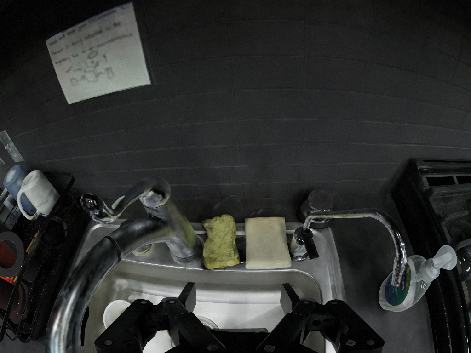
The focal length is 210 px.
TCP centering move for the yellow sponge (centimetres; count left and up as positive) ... 2.1, 0.5
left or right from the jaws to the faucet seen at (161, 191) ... left
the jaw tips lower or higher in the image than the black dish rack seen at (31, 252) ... lower
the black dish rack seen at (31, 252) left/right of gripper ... left
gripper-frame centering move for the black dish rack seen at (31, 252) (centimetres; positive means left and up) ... 36.9, -2.9
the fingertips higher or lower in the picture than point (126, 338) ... higher
